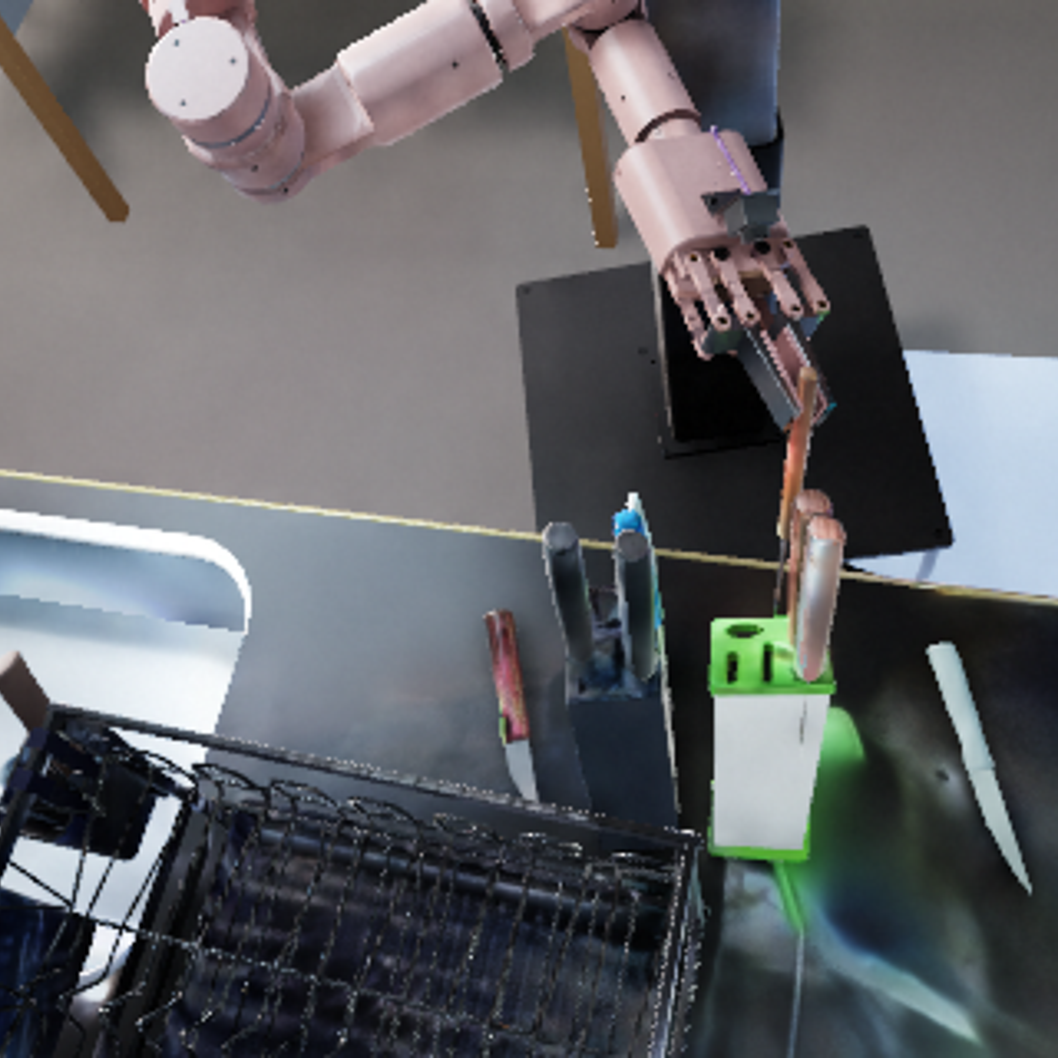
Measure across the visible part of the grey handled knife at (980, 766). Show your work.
Actual span: about 17.7 cm
Edges: (939, 645), (1019, 879)
Span in the image = sqrt((1019 - 939)^2 + (879 - 645)^2) = 247 px
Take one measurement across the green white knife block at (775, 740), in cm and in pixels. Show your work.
Actual span: about 6.6 cm
Edges: (714, 739), (819, 741)
Span in the image = sqrt((819 - 714)^2 + (741 - 739)^2) = 105 px
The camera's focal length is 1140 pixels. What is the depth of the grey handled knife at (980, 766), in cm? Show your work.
Distance from the camera = focal length * actual span / span in the image = 1140 * 17.7 / 247 = 81.7 cm
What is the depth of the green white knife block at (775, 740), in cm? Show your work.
Distance from the camera = focal length * actual span / span in the image = 1140 * 6.6 / 105 = 71.7 cm
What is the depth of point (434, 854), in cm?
86.7
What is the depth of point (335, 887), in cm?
90.1
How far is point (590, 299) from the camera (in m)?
1.841
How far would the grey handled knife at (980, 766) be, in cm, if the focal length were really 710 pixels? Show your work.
Distance from the camera = focal length * actual span / span in the image = 710 * 17.7 / 247 = 50.9 cm
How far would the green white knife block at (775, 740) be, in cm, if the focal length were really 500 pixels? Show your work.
Distance from the camera = focal length * actual span / span in the image = 500 * 6.6 / 105 = 31.4 cm
